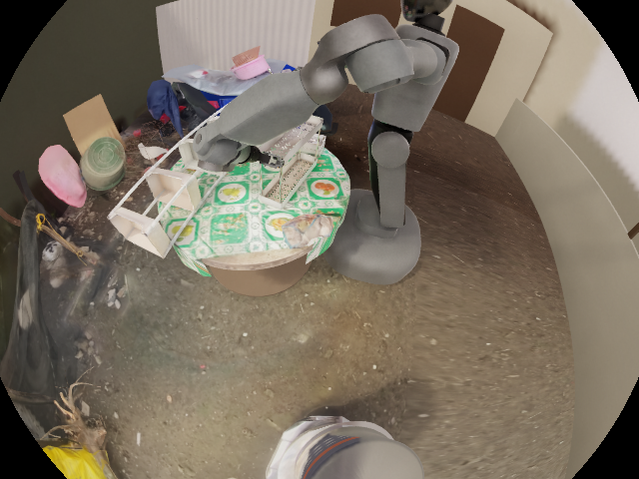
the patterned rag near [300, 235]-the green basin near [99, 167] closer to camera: patterned rag
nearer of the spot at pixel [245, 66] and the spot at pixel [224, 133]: spot at pixel [224, 133]
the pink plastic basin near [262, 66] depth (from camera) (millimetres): 1374
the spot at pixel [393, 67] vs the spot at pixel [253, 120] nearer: spot at pixel [393, 67]
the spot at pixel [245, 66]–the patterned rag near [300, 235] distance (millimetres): 1373
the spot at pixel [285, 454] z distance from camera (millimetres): 663
